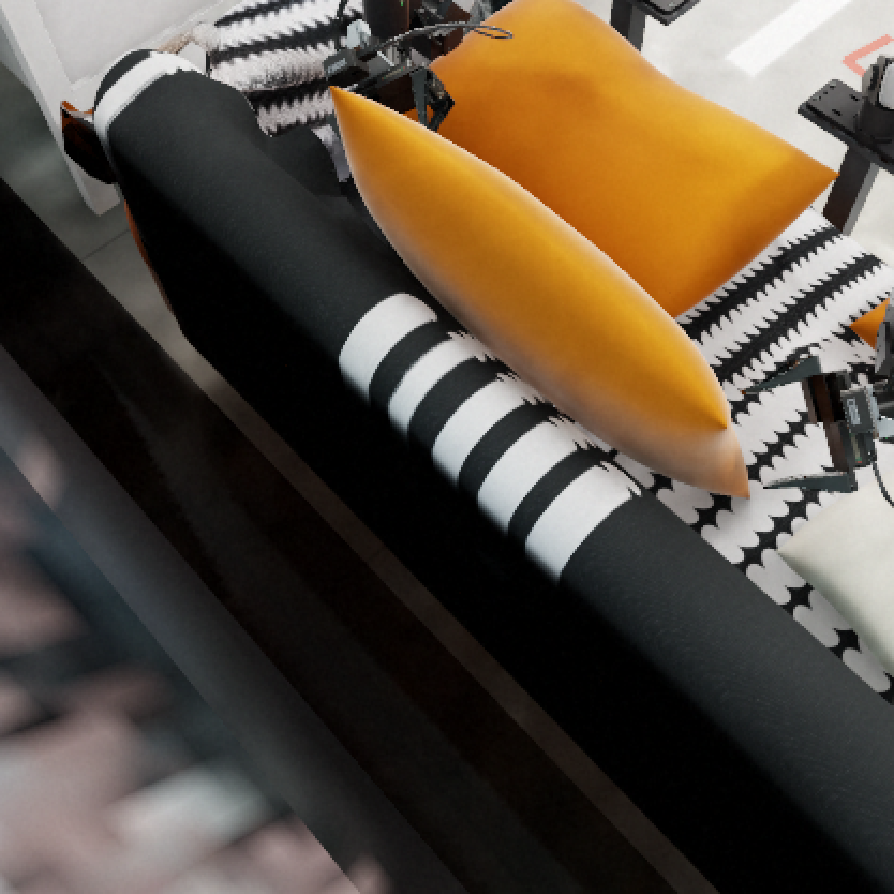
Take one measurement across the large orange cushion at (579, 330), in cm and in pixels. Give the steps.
Real span ≈ 56.6 cm
Edges: (336, 122), (747, 474)
Span in the image = √((747 − 336)² + (474 − 122)²) = 541 px
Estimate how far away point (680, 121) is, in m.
1.429
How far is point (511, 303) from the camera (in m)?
1.066
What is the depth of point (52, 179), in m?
2.122
